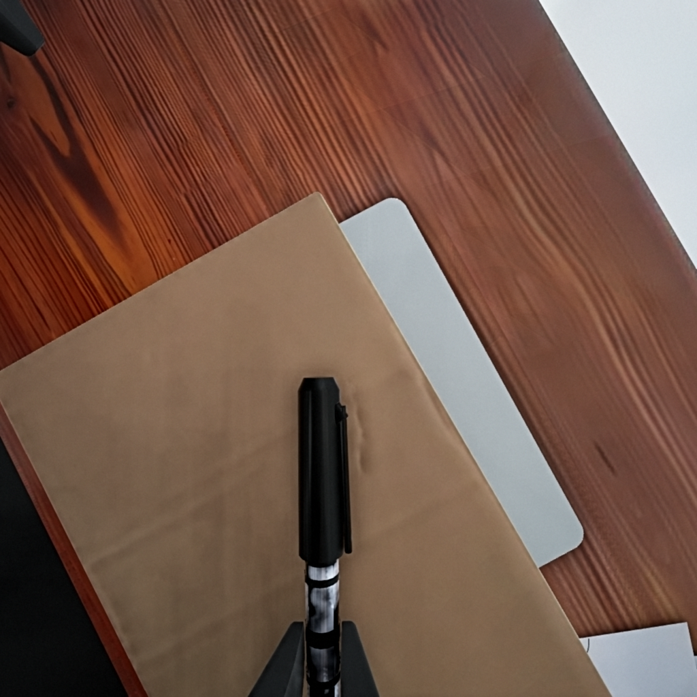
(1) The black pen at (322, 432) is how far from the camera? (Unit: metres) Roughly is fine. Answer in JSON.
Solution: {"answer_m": 0.09}
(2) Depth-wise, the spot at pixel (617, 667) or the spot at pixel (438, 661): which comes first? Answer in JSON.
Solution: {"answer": "spot at pixel (438, 661)"}
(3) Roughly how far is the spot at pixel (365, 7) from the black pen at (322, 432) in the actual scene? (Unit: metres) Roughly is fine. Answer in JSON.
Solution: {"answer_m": 0.33}
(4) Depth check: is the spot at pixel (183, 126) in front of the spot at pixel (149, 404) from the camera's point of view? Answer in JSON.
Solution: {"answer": false}
